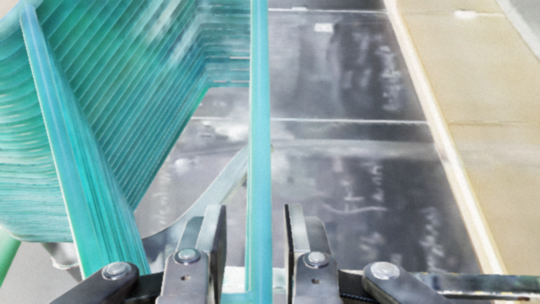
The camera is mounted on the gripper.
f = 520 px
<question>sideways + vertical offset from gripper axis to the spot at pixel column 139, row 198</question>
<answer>113 millimetres left; 102 millimetres down.</answer>
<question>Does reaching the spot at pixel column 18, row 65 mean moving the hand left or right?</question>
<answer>Left.</answer>
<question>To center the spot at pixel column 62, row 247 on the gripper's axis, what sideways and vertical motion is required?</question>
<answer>204 millimetres left; 170 millimetres down.</answer>
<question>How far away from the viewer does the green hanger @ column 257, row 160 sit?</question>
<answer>212 millimetres.</answer>
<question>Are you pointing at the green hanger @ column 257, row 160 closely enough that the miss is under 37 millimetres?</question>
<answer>Yep.</answer>
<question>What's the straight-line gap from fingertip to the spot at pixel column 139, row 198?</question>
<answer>302 millimetres.</answer>
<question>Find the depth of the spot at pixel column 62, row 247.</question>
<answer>528 millimetres.</answer>
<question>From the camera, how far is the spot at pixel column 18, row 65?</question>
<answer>267 millimetres.</answer>
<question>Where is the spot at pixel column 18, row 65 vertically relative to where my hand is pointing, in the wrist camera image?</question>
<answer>46 millimetres up.</answer>
